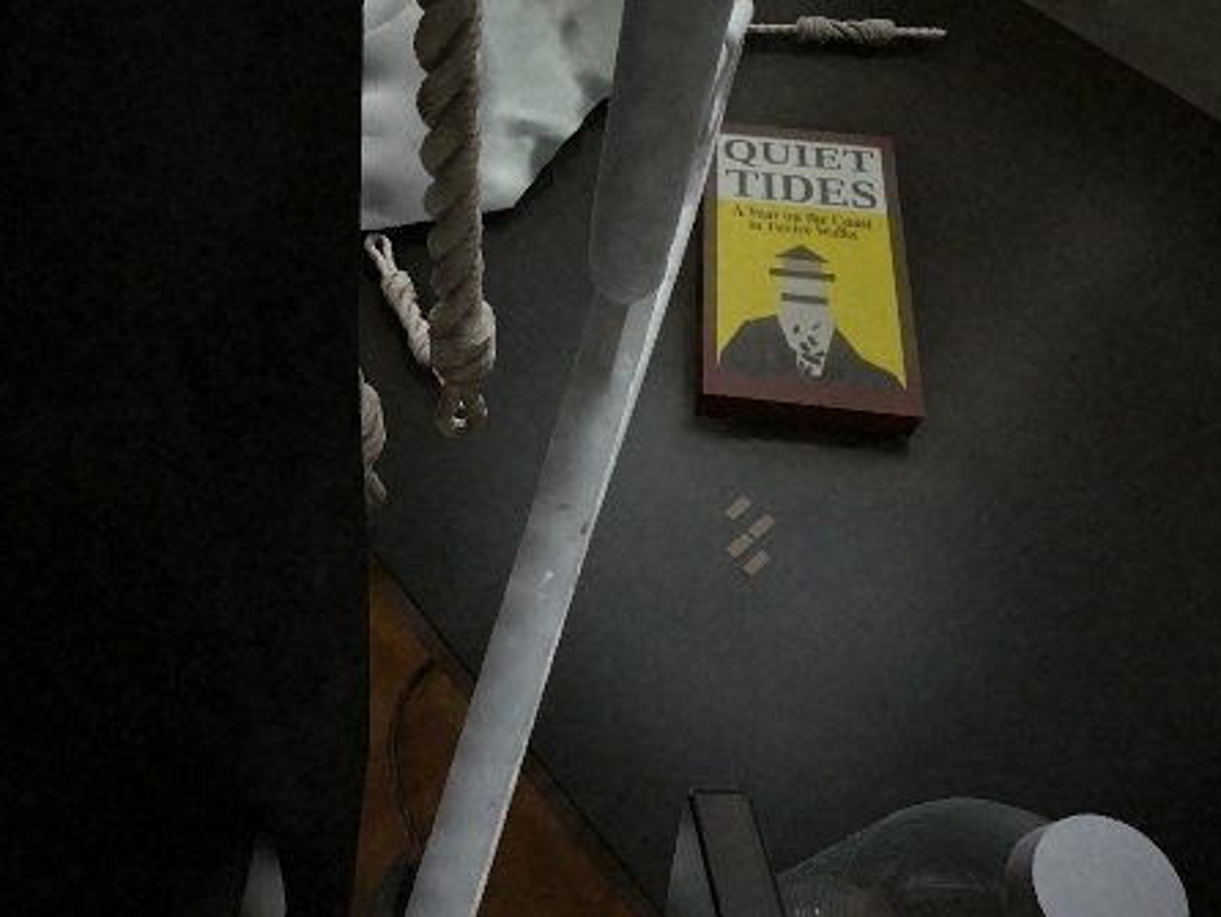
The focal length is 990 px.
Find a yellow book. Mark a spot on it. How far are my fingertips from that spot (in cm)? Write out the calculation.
Where the fingertips would meet: at (474, 831), depth: about 11.3 cm
Yellow book: at (825, 234), depth: about 52.2 cm
Ahead = object depth - fingertip depth = 52.2 - 11.3 = 40.9 cm
Right of the fingertips: about 18.7 cm
Down from the fingertips: about -17.5 cm
Distance = sqrt(ahead^2 + right^2 + down^2) = sqrt(40.9^2 + 18.7^2 + (-17.5)^2) = 48.3 cm
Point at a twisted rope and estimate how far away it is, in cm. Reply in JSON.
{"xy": [458, 179], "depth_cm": 17.7}
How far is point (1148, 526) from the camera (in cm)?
46.1
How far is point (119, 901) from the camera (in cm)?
16.0
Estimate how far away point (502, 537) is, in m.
0.46
